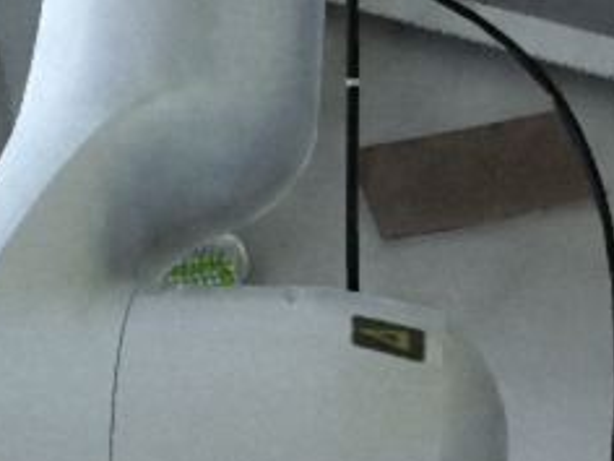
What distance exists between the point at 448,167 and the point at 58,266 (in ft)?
2.749

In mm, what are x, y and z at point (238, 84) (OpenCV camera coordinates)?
(-25, -52, 757)

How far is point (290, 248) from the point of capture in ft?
4.886

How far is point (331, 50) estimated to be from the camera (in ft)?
5.465

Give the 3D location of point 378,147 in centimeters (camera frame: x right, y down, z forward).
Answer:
(5.3, -6.2, 156.1)

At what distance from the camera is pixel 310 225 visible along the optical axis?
150.7cm

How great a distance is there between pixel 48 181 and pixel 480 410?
169 millimetres

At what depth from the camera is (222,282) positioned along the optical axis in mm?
1435

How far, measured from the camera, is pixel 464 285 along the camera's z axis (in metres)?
1.448

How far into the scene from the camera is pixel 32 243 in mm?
727

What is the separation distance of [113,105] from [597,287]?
2.440 feet

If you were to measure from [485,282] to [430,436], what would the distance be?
76.3 centimetres

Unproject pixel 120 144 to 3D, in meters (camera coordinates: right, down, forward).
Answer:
(-0.066, -0.030, 0.744)

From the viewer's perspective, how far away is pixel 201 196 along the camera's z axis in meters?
0.774

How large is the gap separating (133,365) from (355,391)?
74 mm

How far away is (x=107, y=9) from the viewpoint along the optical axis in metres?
0.767

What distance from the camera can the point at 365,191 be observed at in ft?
5.005
